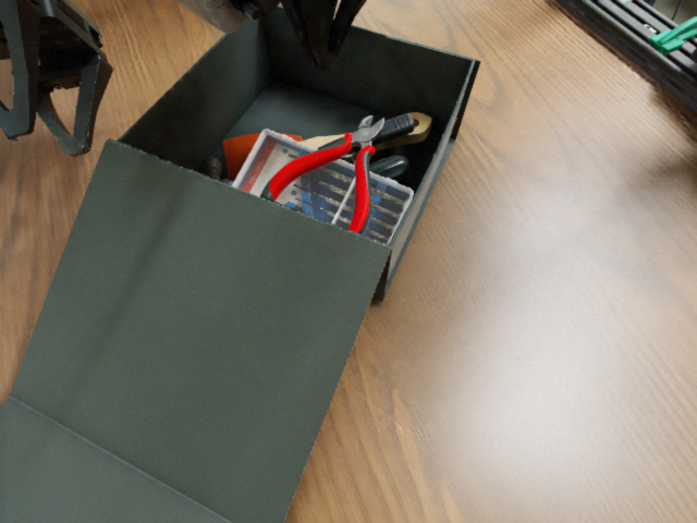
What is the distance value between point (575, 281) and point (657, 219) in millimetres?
100

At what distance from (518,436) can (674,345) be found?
135mm

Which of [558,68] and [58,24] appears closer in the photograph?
[58,24]

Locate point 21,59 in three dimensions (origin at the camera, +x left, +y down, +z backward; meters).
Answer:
(0.195, -0.121, -0.235)

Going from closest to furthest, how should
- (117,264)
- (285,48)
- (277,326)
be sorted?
(277,326) → (117,264) → (285,48)

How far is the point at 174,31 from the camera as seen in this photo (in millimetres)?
448

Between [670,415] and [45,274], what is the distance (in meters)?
0.46

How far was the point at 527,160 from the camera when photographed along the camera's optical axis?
1.173 feet

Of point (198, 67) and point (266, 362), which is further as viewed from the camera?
point (198, 67)

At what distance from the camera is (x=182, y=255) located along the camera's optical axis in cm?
24.4

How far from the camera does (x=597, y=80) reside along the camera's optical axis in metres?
0.41

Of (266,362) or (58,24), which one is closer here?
(266,362)

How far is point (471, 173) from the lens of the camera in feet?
1.15

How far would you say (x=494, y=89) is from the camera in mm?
401

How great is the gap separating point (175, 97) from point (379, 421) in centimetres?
27.2

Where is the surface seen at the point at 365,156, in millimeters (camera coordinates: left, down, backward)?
(-12, -77, -288)

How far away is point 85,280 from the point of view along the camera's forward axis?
255 millimetres

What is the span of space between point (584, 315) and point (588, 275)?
0.04 meters

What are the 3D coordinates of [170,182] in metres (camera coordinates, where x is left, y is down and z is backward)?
(0.112, -0.050, -0.248)

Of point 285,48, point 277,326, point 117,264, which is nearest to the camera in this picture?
point 277,326

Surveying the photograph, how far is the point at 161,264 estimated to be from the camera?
24.6cm

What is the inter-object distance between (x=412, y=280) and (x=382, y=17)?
0.34m

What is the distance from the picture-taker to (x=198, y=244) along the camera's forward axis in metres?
0.24
